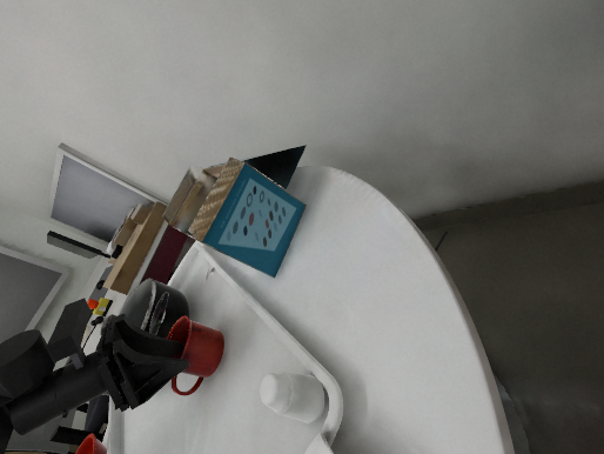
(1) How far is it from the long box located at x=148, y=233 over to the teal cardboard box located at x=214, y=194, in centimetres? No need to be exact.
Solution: 111
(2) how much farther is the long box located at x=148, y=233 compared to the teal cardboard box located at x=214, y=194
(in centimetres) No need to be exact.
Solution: 89
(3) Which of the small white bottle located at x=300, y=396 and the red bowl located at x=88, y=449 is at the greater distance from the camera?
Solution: red bowl
